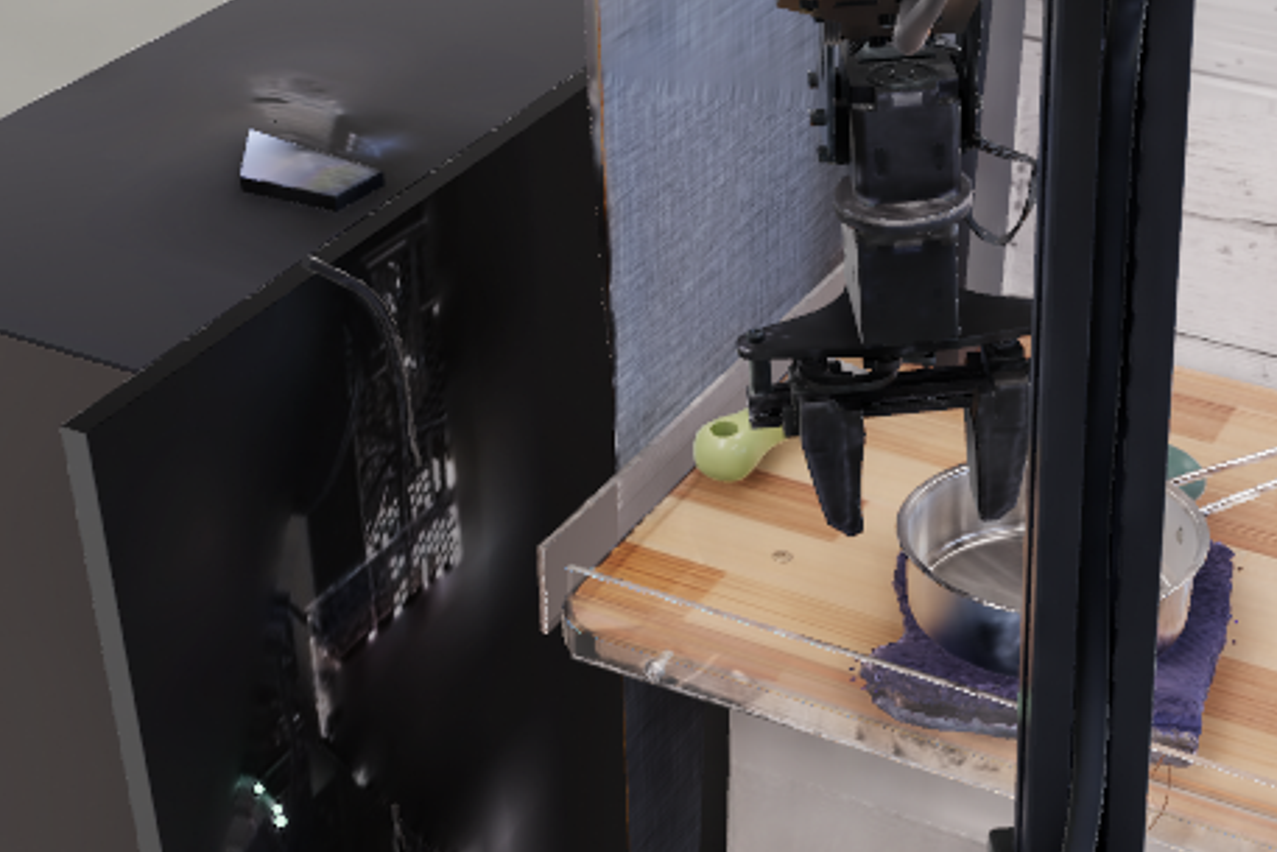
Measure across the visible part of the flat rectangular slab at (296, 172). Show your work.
True size: about 6.0 cm
Edge pixels: (243, 159), (374, 192)
Size in pixels = sqrt((374 - 243)^2 + (192 - 159)^2) = 135 px
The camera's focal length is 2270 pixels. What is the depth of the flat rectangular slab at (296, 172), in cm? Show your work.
Distance = focal length * true size / size in pixels = 2270 * 6.0 / 135 = 100.9 cm
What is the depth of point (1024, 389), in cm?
66.7
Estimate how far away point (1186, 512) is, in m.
0.722
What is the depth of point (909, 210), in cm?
63.2
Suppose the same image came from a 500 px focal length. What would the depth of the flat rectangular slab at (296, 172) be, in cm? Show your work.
Distance = focal length * true size / size in pixels = 500 * 6.0 / 135 = 22.2 cm
